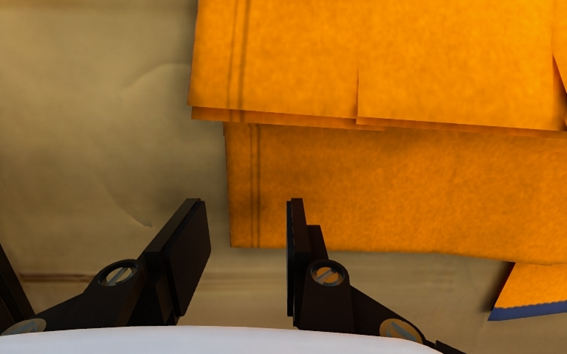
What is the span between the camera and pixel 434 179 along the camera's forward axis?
0.144 metres

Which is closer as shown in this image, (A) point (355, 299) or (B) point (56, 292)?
(A) point (355, 299)

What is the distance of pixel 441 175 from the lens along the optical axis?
0.143 meters

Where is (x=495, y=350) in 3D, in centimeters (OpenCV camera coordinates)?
(18.3, 15.0, 21.0)

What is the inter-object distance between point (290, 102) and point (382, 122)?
0.111 ft

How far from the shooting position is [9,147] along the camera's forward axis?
0.138 metres

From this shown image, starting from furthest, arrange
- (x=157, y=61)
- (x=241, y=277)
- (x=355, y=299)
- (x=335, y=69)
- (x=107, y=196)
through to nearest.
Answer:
1. (x=241, y=277)
2. (x=107, y=196)
3. (x=157, y=61)
4. (x=335, y=69)
5. (x=355, y=299)

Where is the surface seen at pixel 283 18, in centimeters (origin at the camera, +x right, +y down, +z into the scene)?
(0.0, -5.8, 8.9)

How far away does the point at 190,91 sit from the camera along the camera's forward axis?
86mm

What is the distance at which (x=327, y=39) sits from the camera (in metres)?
0.089

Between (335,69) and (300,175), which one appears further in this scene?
(300,175)

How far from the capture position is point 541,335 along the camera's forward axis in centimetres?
20.4

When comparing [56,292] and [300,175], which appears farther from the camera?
[56,292]

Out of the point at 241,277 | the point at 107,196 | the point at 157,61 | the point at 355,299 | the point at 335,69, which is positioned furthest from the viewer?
the point at 241,277

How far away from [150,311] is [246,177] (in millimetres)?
81

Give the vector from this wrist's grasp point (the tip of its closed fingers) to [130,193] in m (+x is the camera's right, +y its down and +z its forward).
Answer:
(-0.077, -0.013, 0.032)

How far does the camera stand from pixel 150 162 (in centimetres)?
14.2

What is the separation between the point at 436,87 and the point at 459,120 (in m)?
0.014

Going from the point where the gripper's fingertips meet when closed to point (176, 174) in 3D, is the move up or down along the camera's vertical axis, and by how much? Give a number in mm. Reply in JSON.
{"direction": "up", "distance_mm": 24}

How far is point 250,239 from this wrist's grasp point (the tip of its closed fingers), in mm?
44

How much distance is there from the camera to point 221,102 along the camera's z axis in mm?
87

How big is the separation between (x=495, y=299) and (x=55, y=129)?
31.7cm

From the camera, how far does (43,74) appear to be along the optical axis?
4.88 inches

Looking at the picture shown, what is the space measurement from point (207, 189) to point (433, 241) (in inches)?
5.90

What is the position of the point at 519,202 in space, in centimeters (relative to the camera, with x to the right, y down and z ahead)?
(13.8, 1.5, 14.2)

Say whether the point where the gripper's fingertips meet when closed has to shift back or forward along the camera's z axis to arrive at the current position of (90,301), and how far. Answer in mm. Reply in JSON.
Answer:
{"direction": "back", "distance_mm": 57}
